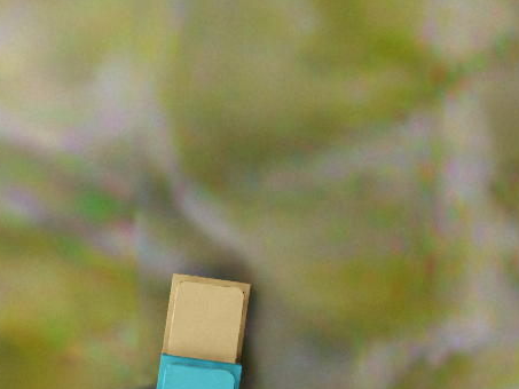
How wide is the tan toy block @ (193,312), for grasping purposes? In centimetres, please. 1.6 cm
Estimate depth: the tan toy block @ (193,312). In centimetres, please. 10.3 cm
